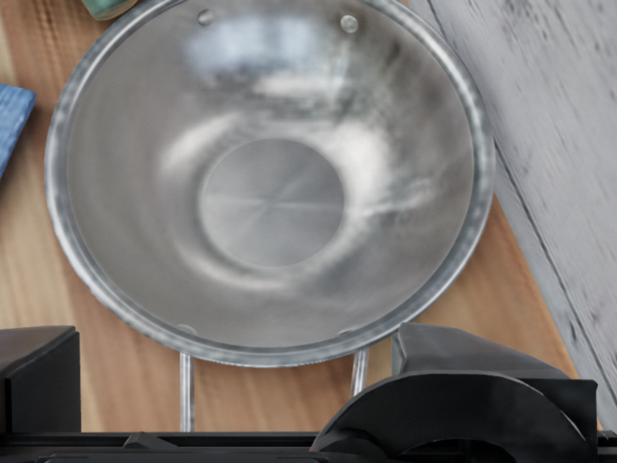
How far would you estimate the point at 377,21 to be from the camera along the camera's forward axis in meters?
0.203

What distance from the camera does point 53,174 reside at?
0.595 feet

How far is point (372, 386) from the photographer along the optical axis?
88 millimetres

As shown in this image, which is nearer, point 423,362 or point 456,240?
point 423,362

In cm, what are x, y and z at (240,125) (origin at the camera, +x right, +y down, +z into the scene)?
(-1.8, -2.7, 21.9)

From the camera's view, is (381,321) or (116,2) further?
(116,2)

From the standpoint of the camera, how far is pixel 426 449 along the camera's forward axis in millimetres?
98

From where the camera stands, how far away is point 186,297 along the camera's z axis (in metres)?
0.194

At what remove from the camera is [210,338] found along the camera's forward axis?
17.8cm

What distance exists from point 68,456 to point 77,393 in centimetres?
6.4

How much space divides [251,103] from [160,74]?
0.98 inches

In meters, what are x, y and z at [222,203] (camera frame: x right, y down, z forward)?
(-0.022, -0.007, 0.212)

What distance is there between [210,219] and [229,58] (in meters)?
0.041

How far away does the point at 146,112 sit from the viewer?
209mm

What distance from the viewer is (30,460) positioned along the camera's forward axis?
3.06 inches

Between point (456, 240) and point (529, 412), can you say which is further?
point (456, 240)

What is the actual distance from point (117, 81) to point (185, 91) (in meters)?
0.019
